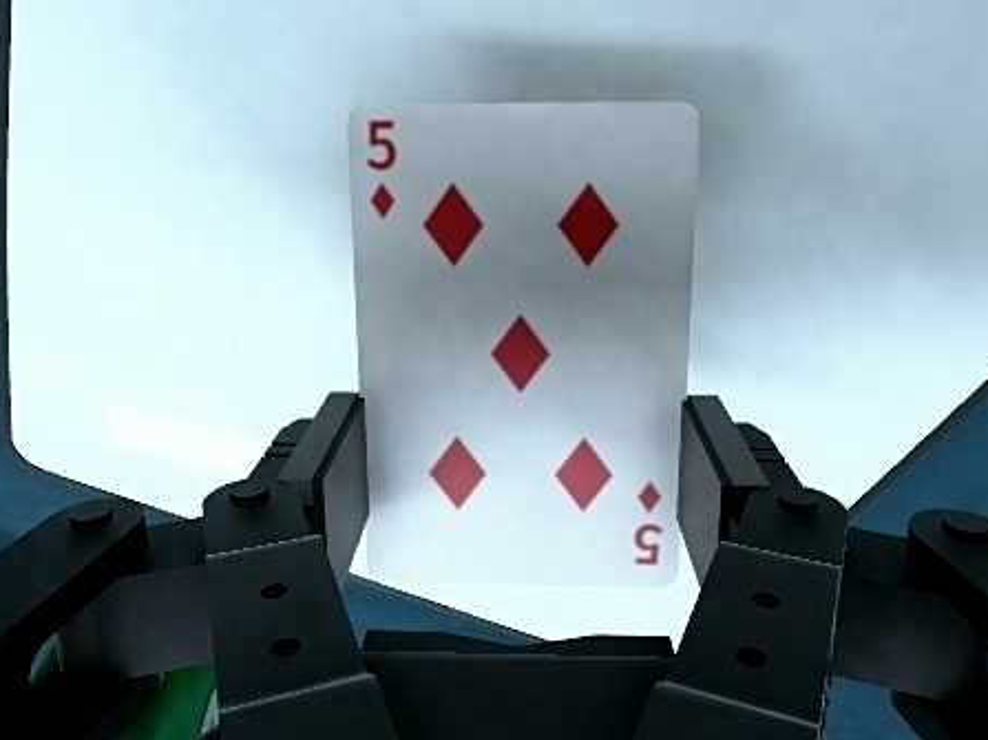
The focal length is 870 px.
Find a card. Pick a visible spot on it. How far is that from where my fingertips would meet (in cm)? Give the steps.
Where the fingertips would meet: at (522, 451), depth ≈ 15.4 cm
Card: at (511, 286), depth ≈ 14.4 cm
Forward = object depth - fingertip depth = 14.4 - 15.4 = -1.0 cm
Right of the fingertips ≈ -0.2 cm
Down from the fingertips ≈ -2.9 cm
Total distance = √(forward² + right² + down²) = √((-1.0)² + (-0.2)² + (-2.9)²) = 3.1 cm
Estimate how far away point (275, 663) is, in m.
0.074
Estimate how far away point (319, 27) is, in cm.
16.4
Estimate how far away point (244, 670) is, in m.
0.073
